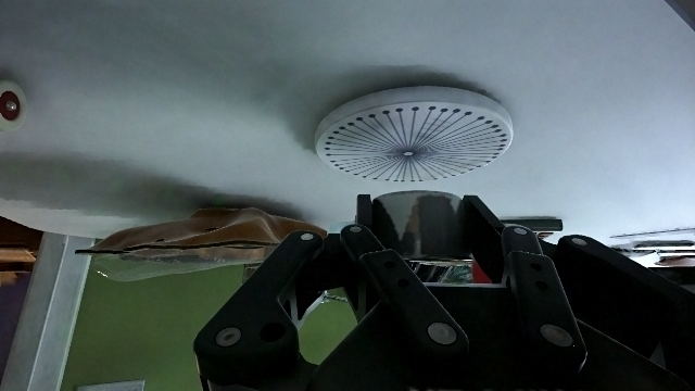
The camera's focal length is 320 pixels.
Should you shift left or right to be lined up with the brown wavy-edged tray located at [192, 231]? Left.
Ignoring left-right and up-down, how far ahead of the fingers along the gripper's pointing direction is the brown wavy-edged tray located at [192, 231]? About 0.102 m.
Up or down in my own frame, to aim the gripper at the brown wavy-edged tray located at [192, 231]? Down.
